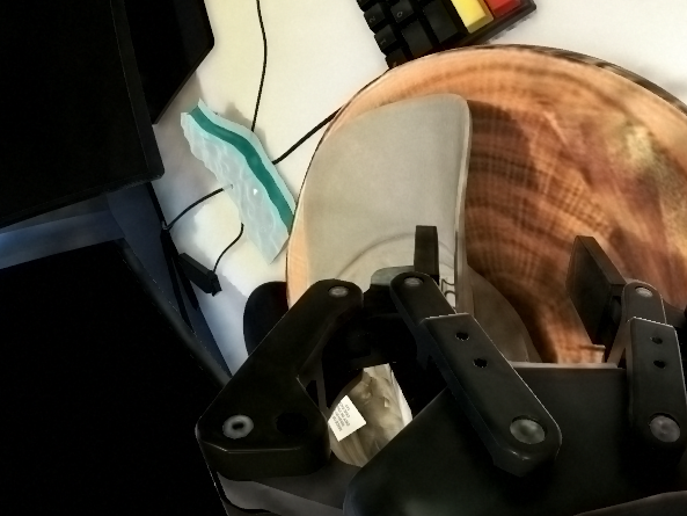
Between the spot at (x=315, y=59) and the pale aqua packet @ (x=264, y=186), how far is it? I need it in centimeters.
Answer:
In the real scene, the pale aqua packet @ (x=264, y=186) and the spot at (x=315, y=59) are separated by 13.5 centimeters, point to point.
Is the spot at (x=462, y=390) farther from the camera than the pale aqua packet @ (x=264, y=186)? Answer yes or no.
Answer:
no
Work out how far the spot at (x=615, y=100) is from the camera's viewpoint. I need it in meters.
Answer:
The spot at (x=615, y=100) is at a depth of 0.180 meters.
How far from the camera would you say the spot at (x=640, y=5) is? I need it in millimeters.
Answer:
From the viewpoint of this photo, the spot at (x=640, y=5) is 202 millimeters away.
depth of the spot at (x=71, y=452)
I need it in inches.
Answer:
From the lens, the spot at (x=71, y=452) is about 12.9 inches away.
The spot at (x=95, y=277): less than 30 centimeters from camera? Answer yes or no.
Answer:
no
